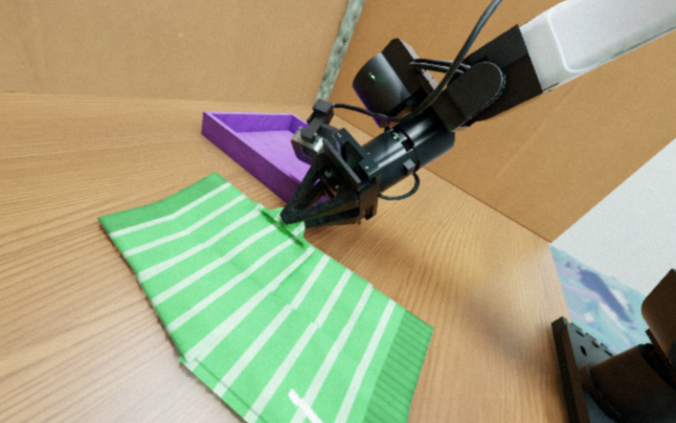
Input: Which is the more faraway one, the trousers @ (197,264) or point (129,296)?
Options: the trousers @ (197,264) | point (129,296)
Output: the trousers @ (197,264)
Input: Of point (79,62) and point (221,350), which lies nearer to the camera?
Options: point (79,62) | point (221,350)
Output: point (221,350)
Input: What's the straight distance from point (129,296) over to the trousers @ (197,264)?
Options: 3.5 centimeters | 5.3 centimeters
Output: 5.3 centimeters
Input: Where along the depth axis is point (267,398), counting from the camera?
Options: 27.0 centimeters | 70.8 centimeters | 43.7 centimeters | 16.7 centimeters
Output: 16.7 centimeters
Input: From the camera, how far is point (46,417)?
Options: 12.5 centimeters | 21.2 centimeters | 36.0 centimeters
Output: 12.5 centimeters
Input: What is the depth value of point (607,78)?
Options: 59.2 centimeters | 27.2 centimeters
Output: 59.2 centimeters
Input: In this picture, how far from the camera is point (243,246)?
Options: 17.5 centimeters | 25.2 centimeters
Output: 25.2 centimeters
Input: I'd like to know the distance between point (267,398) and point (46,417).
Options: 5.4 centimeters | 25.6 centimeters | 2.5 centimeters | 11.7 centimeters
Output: 11.7 centimeters
